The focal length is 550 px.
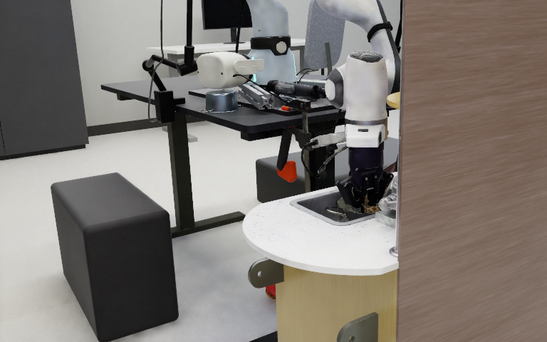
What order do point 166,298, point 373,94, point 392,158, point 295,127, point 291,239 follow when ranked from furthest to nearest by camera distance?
point 392,158
point 166,298
point 295,127
point 373,94
point 291,239

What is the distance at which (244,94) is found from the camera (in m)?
1.668

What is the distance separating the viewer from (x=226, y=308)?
74.37 inches

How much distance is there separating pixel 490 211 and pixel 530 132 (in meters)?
0.164

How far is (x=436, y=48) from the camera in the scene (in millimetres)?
831

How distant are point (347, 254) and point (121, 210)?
1.003m

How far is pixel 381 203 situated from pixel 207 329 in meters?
0.952

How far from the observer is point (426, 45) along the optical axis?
0.818 meters

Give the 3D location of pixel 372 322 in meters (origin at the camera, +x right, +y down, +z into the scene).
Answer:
(0.172, 0.264, 0.961)

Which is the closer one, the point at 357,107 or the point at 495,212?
the point at 495,212

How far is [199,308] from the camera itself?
6.204 feet

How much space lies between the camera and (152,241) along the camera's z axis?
170.3 centimetres

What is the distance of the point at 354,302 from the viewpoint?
1020 millimetres

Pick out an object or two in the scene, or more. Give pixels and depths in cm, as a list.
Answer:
- short metallic cylinder [220, 98]: 150.7 cm
- white vr headset [218, 77]: 148.2 cm
- black cylinder [315, 92]: 153.2 cm

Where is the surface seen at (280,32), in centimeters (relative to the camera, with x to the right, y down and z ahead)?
(2.0, -41.2, 164.2)

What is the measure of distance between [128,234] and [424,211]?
1031 millimetres

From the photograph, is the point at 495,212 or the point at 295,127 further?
the point at 295,127

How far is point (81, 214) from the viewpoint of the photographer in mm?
1711
